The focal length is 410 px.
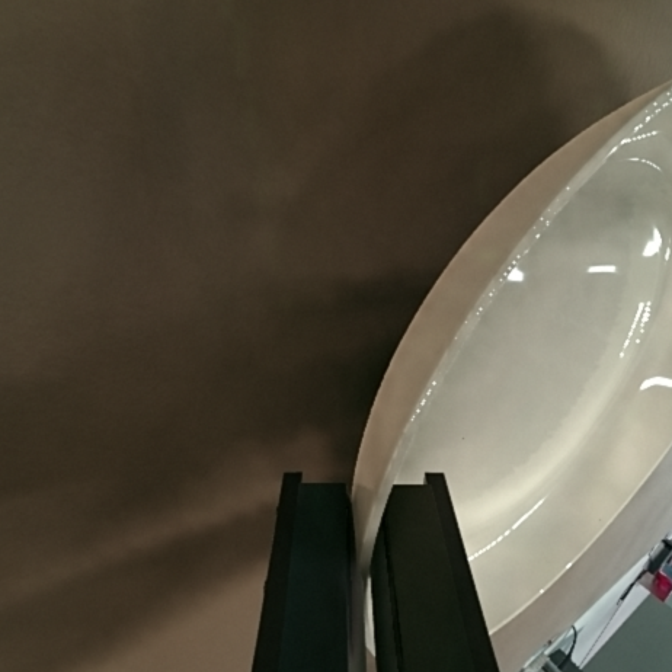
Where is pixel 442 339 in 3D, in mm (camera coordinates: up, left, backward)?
(-1, -18, -67)

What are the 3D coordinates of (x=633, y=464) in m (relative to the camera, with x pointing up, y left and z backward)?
(-0.062, -0.144, -0.193)

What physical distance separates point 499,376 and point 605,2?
127mm

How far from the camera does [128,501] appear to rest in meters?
0.113

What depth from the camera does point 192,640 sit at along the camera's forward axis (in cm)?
15.2

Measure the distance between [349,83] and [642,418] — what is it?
0.652 feet

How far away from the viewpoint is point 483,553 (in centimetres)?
17.4

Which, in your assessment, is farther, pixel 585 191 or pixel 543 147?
pixel 543 147

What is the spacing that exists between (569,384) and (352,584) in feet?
0.391

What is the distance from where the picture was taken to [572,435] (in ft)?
0.590

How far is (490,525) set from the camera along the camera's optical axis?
0.577ft

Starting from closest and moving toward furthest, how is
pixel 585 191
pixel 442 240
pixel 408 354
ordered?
1. pixel 408 354
2. pixel 585 191
3. pixel 442 240

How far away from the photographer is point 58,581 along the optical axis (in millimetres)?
111

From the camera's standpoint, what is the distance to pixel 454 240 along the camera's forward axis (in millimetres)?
141

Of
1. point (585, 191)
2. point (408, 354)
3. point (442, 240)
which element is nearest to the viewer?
point (408, 354)

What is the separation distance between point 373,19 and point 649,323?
0.163m

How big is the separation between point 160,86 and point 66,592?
5.17 inches

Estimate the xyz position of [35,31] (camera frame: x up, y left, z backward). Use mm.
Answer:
(49, 49, -68)

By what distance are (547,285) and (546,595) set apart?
52.6cm

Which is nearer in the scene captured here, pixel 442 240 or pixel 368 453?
pixel 368 453

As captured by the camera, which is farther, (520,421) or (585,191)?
(520,421)

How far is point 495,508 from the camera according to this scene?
0.555ft

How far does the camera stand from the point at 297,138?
9.8 centimetres
